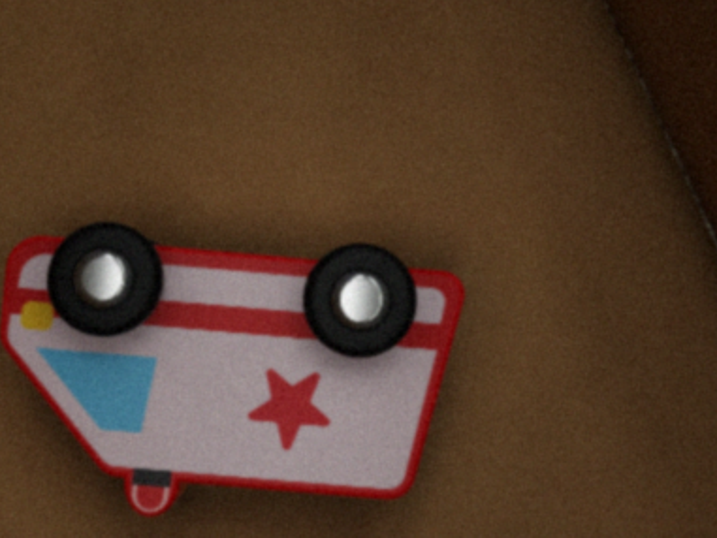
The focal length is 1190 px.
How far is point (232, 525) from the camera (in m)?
0.19
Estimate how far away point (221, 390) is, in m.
0.17
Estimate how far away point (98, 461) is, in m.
0.17
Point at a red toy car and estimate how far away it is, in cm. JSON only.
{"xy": [219, 382], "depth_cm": 17.4}
